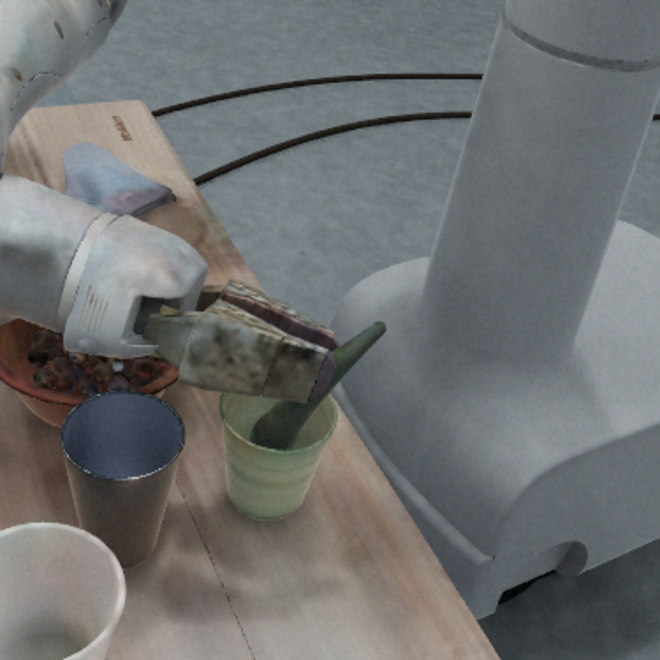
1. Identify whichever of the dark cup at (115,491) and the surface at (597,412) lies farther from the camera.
The surface at (597,412).
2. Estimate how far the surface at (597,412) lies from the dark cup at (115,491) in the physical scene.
Roughly 636 mm.
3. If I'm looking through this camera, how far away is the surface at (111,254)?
Roughly 571 mm.
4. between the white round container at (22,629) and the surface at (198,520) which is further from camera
The surface at (198,520).
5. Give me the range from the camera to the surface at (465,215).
Roughly 962 mm.
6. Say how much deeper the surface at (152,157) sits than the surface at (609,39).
Roughly 242 mm.
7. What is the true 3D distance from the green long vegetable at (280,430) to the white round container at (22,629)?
Roughly 194 mm.
